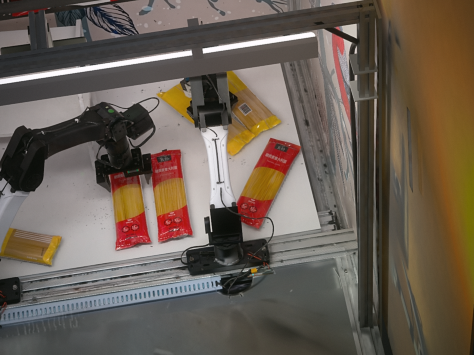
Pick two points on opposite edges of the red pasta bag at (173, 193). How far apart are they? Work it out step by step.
Actual size ~ 8.3 cm
Edge pixels: (153, 196), (185, 192)
Size in the image = sqrt((185 - 153)**2 + (196 - 192)**2) = 32 px
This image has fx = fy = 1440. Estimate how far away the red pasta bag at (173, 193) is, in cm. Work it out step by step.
Depth = focal length * actual size / size in the image = 1440 * 8.3 / 32 = 373.5 cm
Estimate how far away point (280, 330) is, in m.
3.39
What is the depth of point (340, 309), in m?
3.42
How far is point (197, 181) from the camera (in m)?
3.72
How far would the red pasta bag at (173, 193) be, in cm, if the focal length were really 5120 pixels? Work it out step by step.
Depth = focal length * actual size / size in the image = 5120 * 8.3 / 32 = 1328.0 cm
